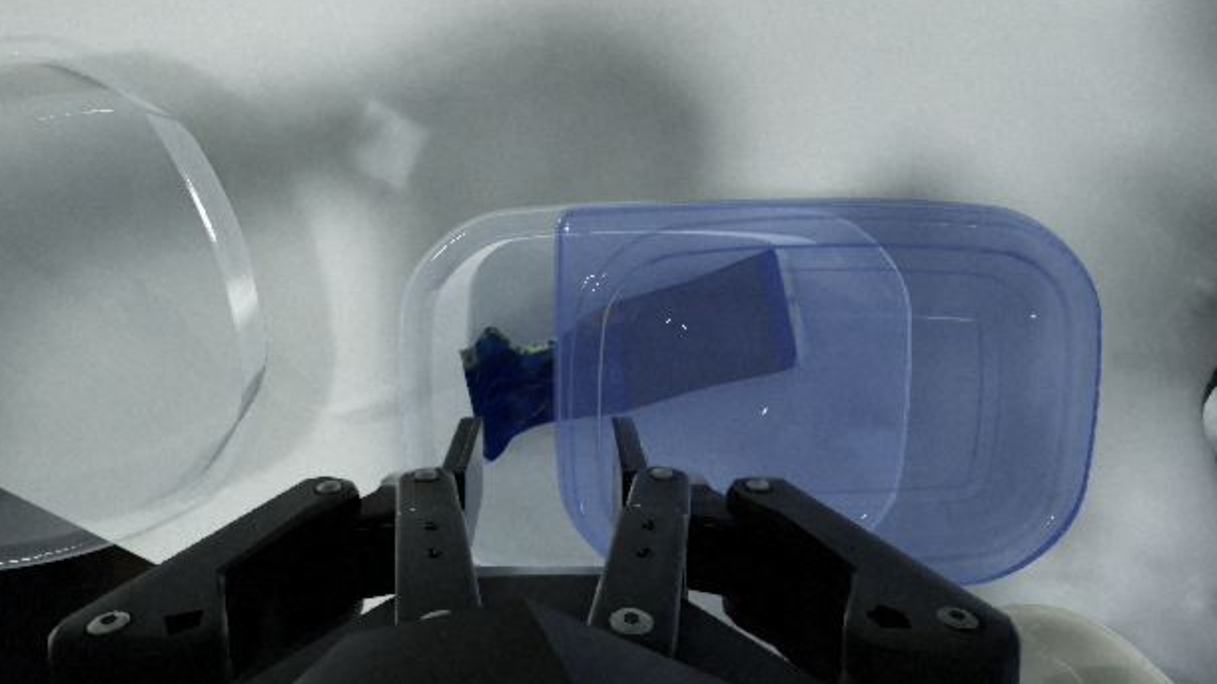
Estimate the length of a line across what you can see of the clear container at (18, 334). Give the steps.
Actual span ≈ 17.1 cm
Opposite edges: (31, 34), (31, 564)
Span in pixels = 564 - 34 = 530 px
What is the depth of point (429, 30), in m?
0.283
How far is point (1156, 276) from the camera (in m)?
0.300
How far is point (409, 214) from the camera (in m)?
0.292
